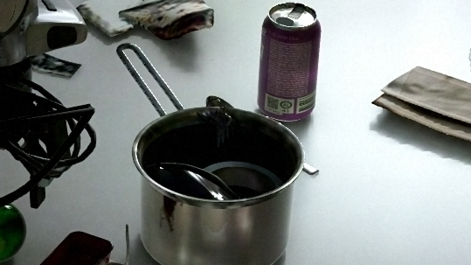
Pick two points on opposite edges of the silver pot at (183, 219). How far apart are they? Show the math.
Actual size ≈ 17.3 cm
Opposite edges: (135, 166), (302, 145)
Apparent size = √((302 - 135)² + (166 - 145)²) = 168 px
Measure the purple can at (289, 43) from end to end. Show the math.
Actual size ≈ 13.1 cm
Opposite edges: (284, 121), (293, 2)
Apparent size = √((293 - 284)² + (121 - 2)²) = 119 px
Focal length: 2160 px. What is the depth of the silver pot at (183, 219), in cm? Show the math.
Distance = focal length × actual size / apparent size = 2160 × 17.3 / 168 = 222.4 cm
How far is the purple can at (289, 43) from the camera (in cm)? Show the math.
Distance = focal length × actual size / apparent size = 2160 × 13.1 / 119 = 237.8 cm
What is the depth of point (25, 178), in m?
2.280
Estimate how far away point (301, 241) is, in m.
2.215
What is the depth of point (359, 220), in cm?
225.2
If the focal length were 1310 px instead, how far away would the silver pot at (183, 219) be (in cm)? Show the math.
Distance = focal length × actual size / apparent size = 1310 × 17.3 / 168 = 134.9 cm
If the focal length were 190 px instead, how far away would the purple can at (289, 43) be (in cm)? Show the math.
Distance = focal length × actual size / apparent size = 190 × 13.1 / 119 = 20.9 cm
